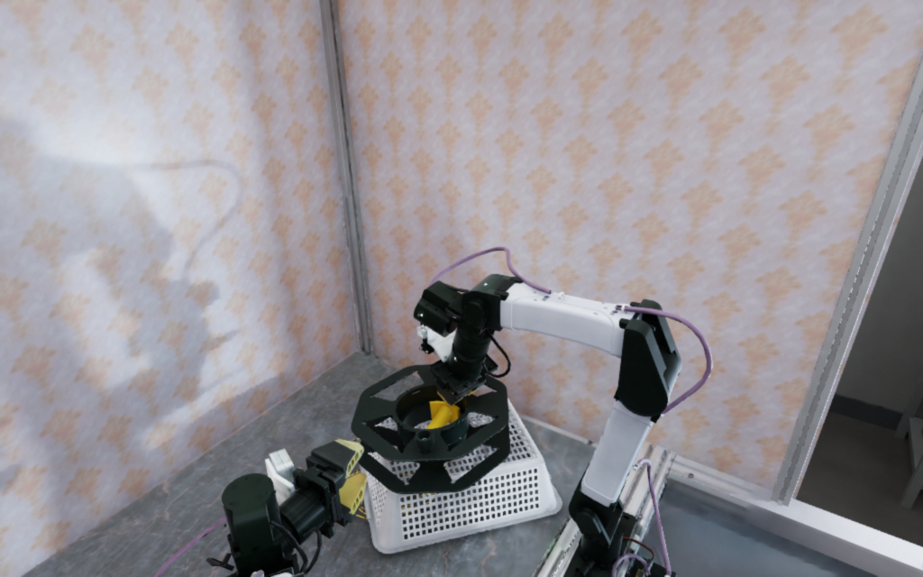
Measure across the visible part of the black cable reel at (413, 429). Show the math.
True size: about 25.2 cm
Endpoints: (351, 431), (509, 426)
Apparent size = sqrt((509 - 351)^2 + (431 - 426)^2) = 158 px
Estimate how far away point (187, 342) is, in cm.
106.9
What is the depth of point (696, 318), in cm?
101.5
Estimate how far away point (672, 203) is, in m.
0.957
